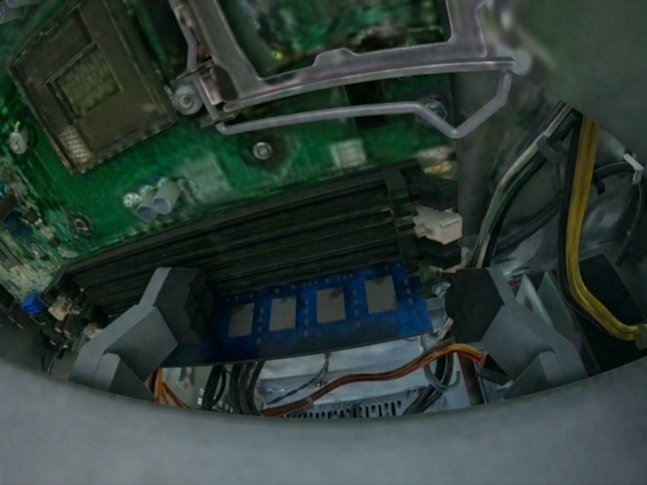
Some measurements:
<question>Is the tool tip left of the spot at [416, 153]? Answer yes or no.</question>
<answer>Yes</answer>
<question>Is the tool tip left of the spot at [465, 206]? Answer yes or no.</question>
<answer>Yes</answer>
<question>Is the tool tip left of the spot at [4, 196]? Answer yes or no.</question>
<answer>No</answer>
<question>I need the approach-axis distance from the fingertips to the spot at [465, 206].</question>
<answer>Approximately 2.2 centimetres</answer>
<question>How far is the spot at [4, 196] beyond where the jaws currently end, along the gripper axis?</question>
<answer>Approximately 0.6 centimetres</answer>
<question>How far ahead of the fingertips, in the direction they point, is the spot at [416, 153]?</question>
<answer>Approximately 1.0 centimetres</answer>
